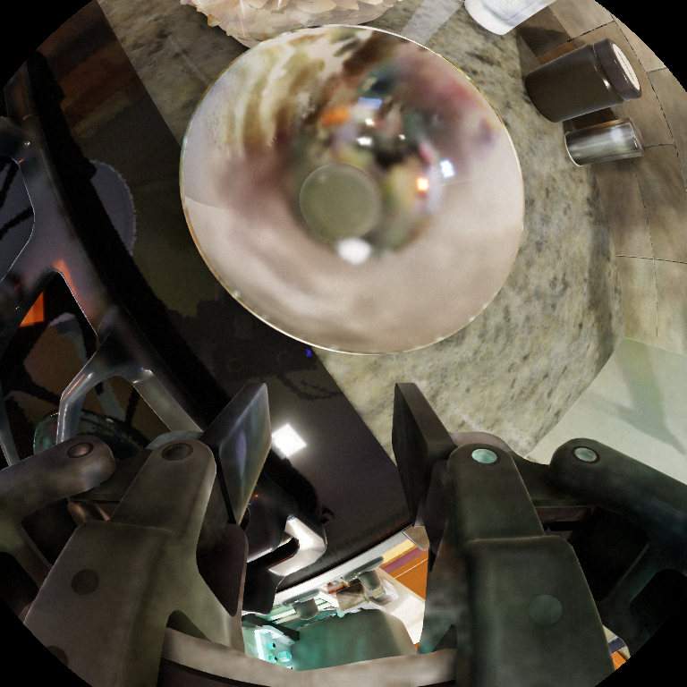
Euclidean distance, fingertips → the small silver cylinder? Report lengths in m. That's about 0.269 m.
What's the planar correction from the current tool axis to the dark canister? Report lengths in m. You'd go 0.158 m to the right and 0.192 m up.
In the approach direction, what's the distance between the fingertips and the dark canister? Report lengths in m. Around 0.072 m to go.
